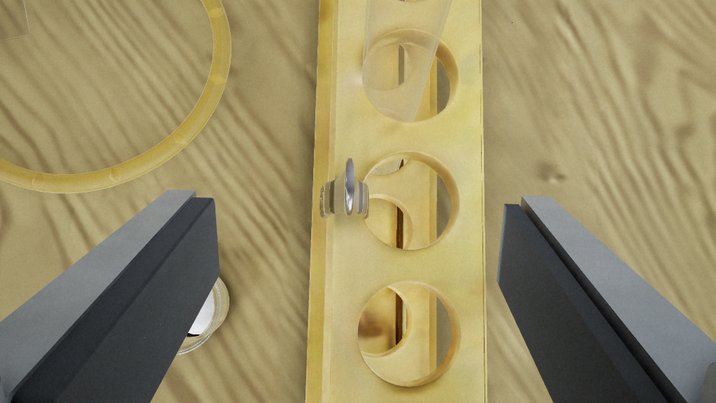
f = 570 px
**What is the distance between the camera and the yellow rubber tube seen at [73, 185]?
A: 19.3 in
B: 10.6 in
C: 3.2 in
D: 5.9 in**
B

**Please give distance of the spot at pixel [168, 215] from the yellow rubber tube seen at [73, 185].
A: 8.9 in
B: 4.5 in**
A

**In this picture, how far from the camera is the spot at pixel [224, 206]?
A: 11.2 in
B: 6.3 in
C: 19.9 in**
A

**Estimate depth: the spot at pixel [489, 187].
A: 8.2 in
B: 5.7 in
C: 11.8 in**
C

**For the spot at pixel [303, 86] and the spot at pixel [334, 191], which is farther from the camera?
A: the spot at pixel [303, 86]
B: the spot at pixel [334, 191]**
A

